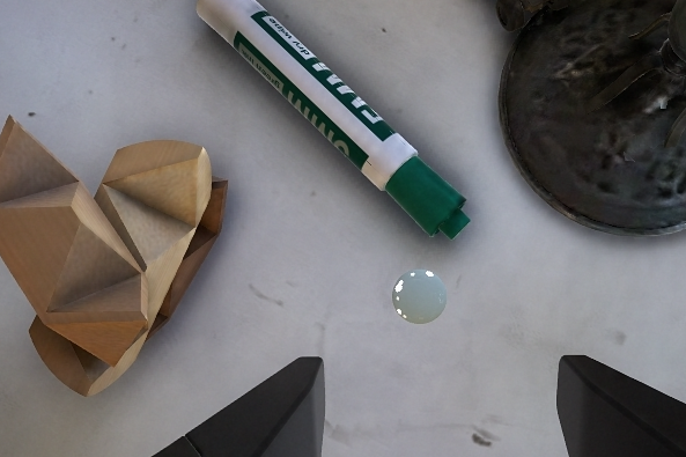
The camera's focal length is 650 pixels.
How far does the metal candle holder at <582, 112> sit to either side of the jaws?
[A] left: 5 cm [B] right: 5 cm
B
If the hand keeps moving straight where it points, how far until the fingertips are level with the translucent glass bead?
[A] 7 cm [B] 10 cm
B
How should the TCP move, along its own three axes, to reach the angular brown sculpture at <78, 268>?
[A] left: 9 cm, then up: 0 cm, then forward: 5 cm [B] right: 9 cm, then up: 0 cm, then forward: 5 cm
A
